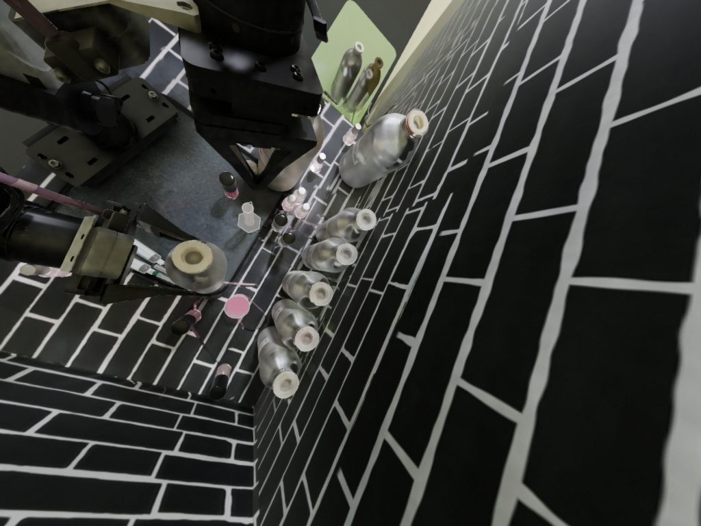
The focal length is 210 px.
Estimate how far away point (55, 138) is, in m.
0.31
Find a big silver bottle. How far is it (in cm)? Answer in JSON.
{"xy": [379, 159], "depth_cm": 38.9}
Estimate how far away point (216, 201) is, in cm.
43.5
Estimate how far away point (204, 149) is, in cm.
42.6
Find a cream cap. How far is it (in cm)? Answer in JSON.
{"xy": [189, 257], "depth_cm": 22.7}
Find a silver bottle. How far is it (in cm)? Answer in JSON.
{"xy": [326, 256], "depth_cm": 35.2}
